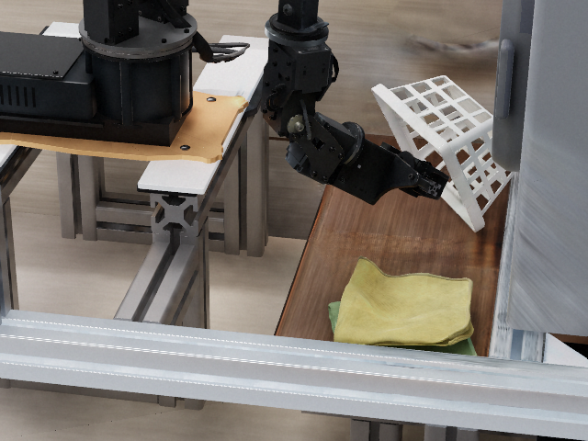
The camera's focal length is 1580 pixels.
Q: Which is further off, the yellow cloth at x=424, y=322 or point x=426, y=213?
[a] the yellow cloth at x=424, y=322 [b] point x=426, y=213
A: [b] point x=426, y=213
Q: the camera and the white plastic basket at x=390, y=107 more than 0.68 m apart?
[a] No [b] Yes
A: [b] Yes
Q: Where along the depth axis is point x=541, y=266, counting from the camera?
[a] 1.69 m [b] 1.16 m
A: [b] 1.16 m
